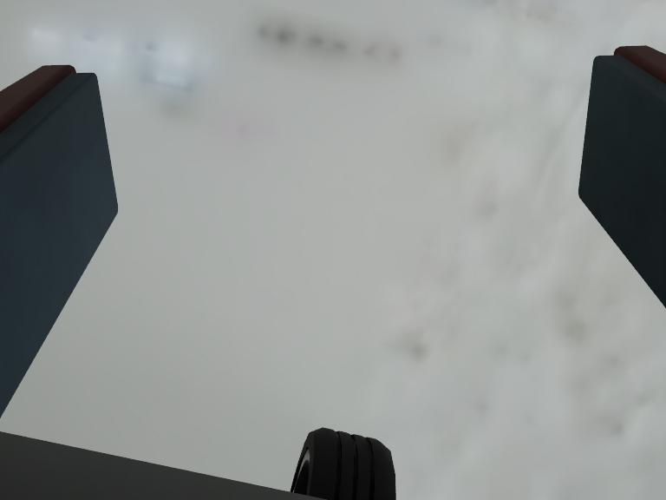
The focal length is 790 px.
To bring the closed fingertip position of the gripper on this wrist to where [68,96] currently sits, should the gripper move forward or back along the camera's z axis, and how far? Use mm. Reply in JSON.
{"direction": "back", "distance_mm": 21}

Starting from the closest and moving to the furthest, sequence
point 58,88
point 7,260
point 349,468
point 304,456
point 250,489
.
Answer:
point 7,260
point 58,88
point 250,489
point 349,468
point 304,456

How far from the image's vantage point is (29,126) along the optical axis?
0.260 ft

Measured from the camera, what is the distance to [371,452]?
432 mm

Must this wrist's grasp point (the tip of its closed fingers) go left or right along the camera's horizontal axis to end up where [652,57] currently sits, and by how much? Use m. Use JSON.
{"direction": "right", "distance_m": 0.036}

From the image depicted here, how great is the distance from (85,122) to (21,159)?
2.1cm

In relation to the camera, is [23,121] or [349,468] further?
[349,468]

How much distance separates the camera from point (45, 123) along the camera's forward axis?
81mm

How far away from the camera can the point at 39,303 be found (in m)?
0.078

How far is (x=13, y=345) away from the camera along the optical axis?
0.071m

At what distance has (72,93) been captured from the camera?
9.1cm

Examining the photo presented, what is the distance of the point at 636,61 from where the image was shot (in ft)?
0.310

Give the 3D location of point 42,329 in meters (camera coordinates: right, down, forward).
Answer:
(-0.029, 0.008, 0.078)

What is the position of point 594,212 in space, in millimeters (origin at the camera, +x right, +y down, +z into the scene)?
(34, -5, 102)

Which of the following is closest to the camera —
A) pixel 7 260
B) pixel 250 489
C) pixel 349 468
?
pixel 7 260

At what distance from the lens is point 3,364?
0.226 feet

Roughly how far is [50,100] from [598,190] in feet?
0.219

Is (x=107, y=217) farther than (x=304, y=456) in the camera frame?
No

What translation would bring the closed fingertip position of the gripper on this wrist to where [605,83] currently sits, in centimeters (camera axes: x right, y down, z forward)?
(3.2, -0.2, -1.4)

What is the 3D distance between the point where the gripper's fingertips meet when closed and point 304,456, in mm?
398

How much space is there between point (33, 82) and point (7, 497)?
21.8 cm

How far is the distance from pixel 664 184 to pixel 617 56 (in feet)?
0.083

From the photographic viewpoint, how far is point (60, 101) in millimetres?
88

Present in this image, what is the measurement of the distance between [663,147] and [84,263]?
0.065 metres

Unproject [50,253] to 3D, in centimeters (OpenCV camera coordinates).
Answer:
(-2.9, 0.0, 8.2)
